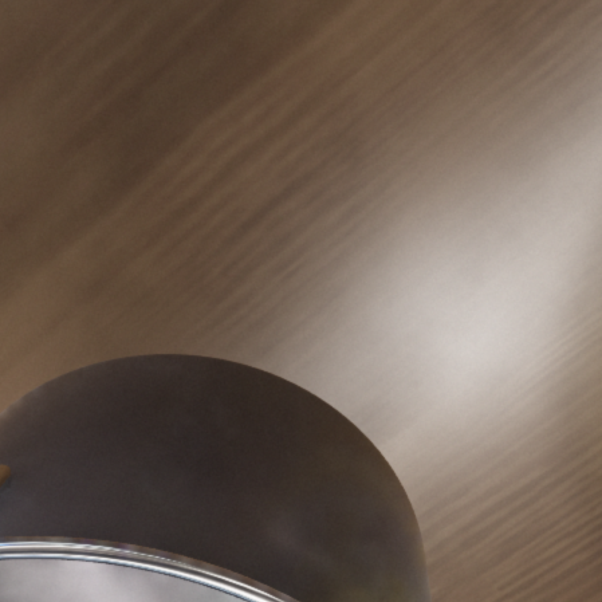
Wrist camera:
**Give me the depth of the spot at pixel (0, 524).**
The spot at pixel (0, 524) sits about 9.7 cm away.

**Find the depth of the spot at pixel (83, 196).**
That's 20.6 cm.

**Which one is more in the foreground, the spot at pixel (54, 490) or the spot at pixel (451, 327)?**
The spot at pixel (54, 490).

